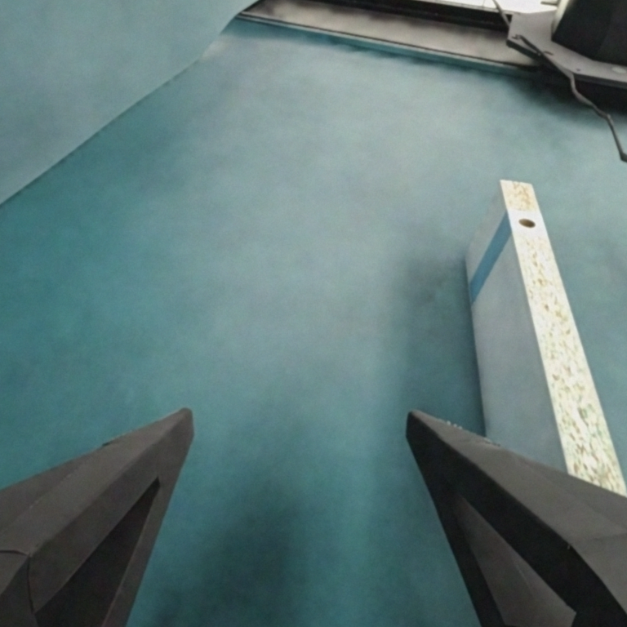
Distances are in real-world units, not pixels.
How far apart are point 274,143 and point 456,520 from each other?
302 millimetres

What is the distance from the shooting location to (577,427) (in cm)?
13.9

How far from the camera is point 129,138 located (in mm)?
331

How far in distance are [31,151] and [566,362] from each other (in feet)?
1.095

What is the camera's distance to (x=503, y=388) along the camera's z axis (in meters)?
0.184

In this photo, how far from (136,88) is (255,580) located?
0.383 metres

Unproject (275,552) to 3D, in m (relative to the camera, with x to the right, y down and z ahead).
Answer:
(-0.014, 0.087, 0.158)

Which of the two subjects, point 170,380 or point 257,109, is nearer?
point 170,380

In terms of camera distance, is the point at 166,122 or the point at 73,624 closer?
the point at 73,624

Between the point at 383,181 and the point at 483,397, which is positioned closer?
the point at 483,397

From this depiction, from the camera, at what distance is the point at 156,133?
338 millimetres

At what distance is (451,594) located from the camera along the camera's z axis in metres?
0.154

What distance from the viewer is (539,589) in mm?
102

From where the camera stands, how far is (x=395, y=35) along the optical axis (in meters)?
0.521

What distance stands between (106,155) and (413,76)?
0.304 m

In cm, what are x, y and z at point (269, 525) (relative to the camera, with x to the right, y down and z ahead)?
(-1.7, 8.0, 16.4)

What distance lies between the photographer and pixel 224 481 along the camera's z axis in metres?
0.172
